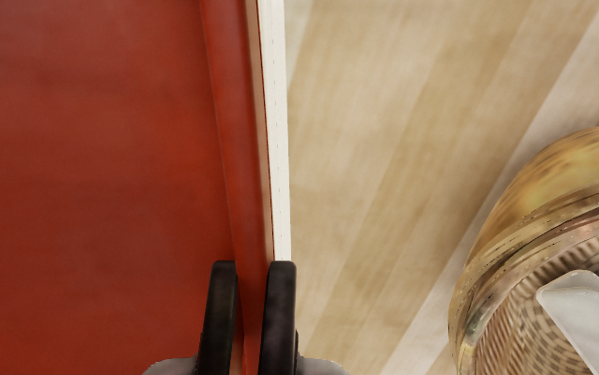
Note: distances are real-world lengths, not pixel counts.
the point at (573, 291) to the point at (10, 333) dist: 21.6cm
camera distance difference the point at (99, 328) vs the point at (49, 107): 4.3cm
greater camera distance (the point at (10, 333), the point at (349, 365)): The point at (349, 365)
d_depth(the point at (505, 139), the point at (124, 227)): 10.5cm
the point at (573, 291) distance from lens: 23.4cm
the point at (505, 139)–the point at (99, 328) distance: 17.9cm
